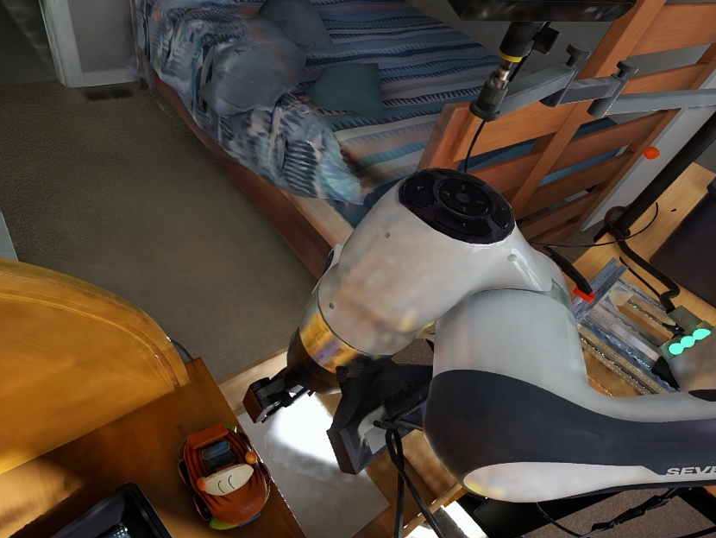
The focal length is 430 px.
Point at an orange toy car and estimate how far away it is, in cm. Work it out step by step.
Pixel: (205, 464)
Opposite edges: (202, 428), (249, 521)
Apparent size = sqrt((249 - 202)**2 + (521 - 428)**2) = 104 px
Actual size ~ 11.6 cm
Distance from the camera = focal length * actual size / apparent size = 430 * 11.6 / 104 = 48.0 cm
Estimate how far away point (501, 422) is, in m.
0.231
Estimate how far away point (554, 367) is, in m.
0.248
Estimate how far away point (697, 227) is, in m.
0.921
